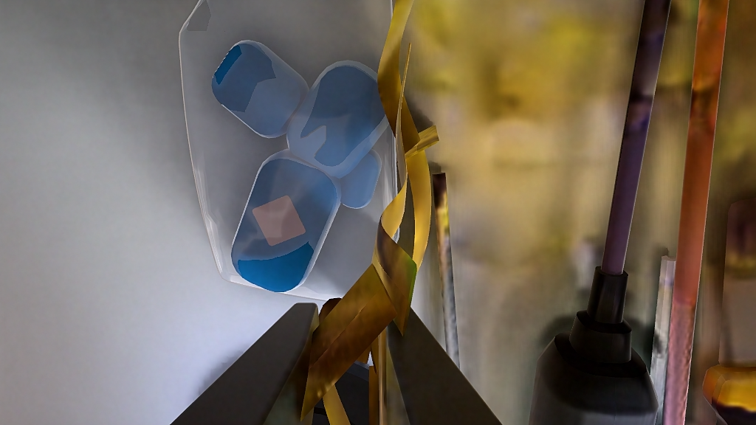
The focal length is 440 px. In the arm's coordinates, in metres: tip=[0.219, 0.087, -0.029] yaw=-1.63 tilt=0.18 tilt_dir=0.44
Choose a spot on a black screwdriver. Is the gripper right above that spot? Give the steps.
Black screwdriver: pixel (584, 378)
Spot straight below the gripper: (377, 235)
Offset right in the image ≈ 0.061 m
Offset up in the image ≈ -0.034 m
Image right, in the arm's axes = (cos(yaw), sin(yaw)) = (cos(-1.63), sin(-1.63)) = (-0.059, -0.998)
Image up, in the arm's axes = (-sin(yaw), cos(yaw)) = (0.998, -0.059)
Move = offset right · image right + offset up · image up = 0.061 · (-0.059, -0.998) + (-0.034) · (0.998, -0.059) = (-0.038, -0.059) m
Target = tip + move = (0.219, 0.087) + (-0.038, -0.059) = (0.181, 0.028) m
Length of the move = √((-0.038)² + (-0.059)²) = 0.070 m
Lined up (within 0.02 m)? 0.070 ≥ 0.02, so no
